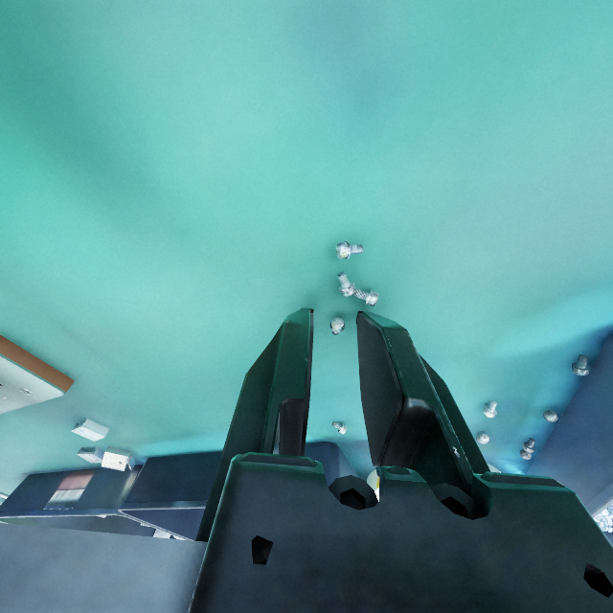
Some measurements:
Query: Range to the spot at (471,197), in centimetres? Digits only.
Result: 7.8
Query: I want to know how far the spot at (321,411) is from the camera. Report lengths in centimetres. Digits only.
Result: 15.8
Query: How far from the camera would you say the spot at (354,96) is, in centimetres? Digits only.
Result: 6.5
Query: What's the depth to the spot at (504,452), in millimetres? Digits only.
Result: 175
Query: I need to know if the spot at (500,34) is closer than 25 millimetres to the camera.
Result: No.
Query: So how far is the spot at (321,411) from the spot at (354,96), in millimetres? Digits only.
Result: 143
